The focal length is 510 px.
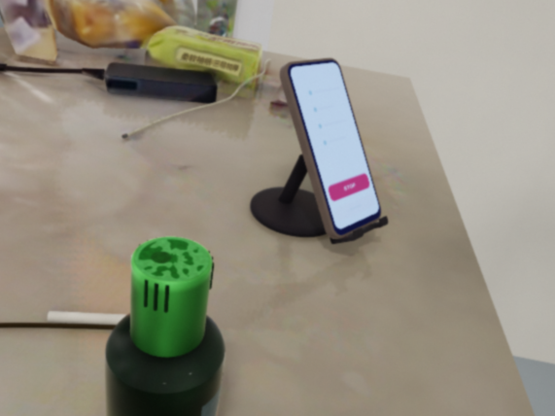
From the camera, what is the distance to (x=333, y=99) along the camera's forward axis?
49.7cm

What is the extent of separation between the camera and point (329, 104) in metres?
0.49

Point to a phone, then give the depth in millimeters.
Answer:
(343,169), 491 millimeters

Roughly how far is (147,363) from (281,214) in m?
0.31

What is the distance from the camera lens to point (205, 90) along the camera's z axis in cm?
79.2

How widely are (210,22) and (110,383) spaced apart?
95.5 cm

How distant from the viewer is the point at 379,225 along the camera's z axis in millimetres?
497

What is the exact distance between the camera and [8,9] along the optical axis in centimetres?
79.4

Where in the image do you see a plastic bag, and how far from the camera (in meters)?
[105, 2], 0.908 meters

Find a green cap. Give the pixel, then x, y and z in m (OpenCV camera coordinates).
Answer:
[168,319], at (-0.049, 0.050, 0.229)

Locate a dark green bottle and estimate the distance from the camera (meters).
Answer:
(173, 392), 0.237 meters

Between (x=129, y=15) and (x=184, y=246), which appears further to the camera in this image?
(x=129, y=15)

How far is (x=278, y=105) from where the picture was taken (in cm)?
82.8

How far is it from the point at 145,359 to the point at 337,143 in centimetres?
30.8

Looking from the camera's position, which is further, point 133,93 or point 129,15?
point 129,15

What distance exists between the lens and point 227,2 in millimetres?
1061

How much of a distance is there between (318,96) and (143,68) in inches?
16.92

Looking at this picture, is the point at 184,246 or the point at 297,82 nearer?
the point at 184,246

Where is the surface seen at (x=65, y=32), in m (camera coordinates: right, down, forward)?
(-0.341, -0.283, 0.829)

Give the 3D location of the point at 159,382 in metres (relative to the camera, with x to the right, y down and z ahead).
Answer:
(-0.054, 0.081, 0.236)

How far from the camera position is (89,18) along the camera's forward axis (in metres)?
0.88
